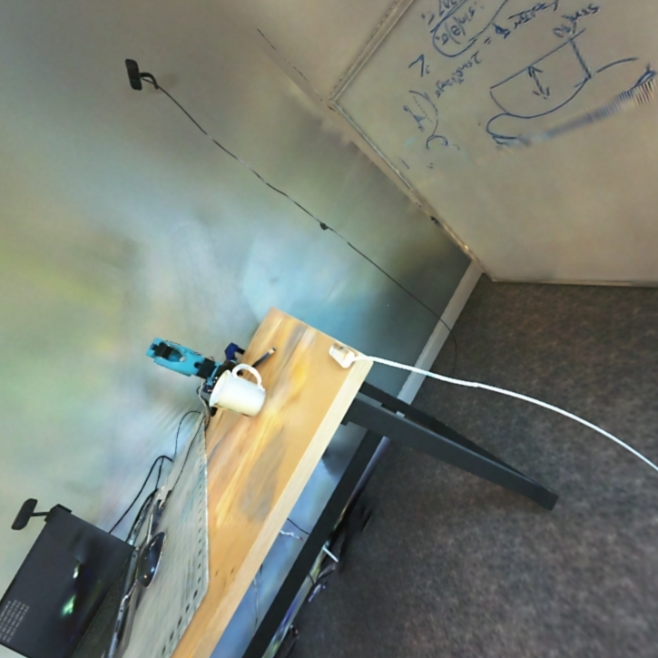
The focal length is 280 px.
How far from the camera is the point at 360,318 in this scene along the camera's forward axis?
1.231m

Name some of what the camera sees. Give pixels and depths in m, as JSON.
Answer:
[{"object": "mug", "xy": [239, 395], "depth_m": 0.584}, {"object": "laptop", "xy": [50, 608], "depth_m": 0.806}, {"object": "computer mouse", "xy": [147, 561], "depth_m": 0.643}]

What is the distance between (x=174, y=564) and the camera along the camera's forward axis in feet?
1.919

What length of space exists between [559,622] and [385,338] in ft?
3.138

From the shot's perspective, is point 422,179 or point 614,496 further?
point 422,179

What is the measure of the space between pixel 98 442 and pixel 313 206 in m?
1.098

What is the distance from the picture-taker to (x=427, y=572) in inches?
40.27

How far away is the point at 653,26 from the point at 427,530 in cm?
139.6

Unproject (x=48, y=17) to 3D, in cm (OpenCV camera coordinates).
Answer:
(-71.0, -78.8, 68.5)

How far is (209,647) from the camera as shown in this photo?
1.351 feet

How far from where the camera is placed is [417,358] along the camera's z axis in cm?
139.9

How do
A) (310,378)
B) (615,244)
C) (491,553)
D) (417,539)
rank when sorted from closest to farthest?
1. (310,378)
2. (615,244)
3. (491,553)
4. (417,539)

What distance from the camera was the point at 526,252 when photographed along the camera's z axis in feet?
3.511

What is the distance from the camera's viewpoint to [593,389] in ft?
2.951

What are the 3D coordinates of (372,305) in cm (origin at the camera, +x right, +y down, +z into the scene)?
(18.9, -10.7, 124.2)

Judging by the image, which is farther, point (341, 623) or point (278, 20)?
point (341, 623)

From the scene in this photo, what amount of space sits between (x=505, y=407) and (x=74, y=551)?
4.820 feet

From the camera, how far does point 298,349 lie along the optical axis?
0.607 metres
